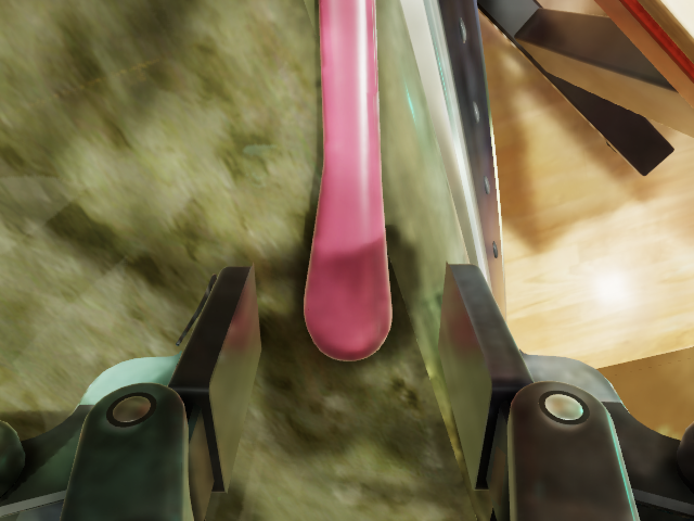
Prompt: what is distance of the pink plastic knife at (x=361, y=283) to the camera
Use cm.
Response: Roughly 12.8 centimeters

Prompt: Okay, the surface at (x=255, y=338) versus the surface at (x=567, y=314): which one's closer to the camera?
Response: The surface at (x=255, y=338)

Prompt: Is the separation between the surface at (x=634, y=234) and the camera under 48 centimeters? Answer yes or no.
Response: No

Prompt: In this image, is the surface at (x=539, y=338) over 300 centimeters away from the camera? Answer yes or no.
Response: No

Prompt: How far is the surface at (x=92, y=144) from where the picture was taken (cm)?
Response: Roughly 12.5 centimeters

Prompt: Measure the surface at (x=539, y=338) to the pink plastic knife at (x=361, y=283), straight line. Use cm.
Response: Roughly 123.2 centimeters

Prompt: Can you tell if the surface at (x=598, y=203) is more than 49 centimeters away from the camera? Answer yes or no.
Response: Yes

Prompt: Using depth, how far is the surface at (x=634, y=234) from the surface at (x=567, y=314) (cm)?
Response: Roughly 22.6 centimeters

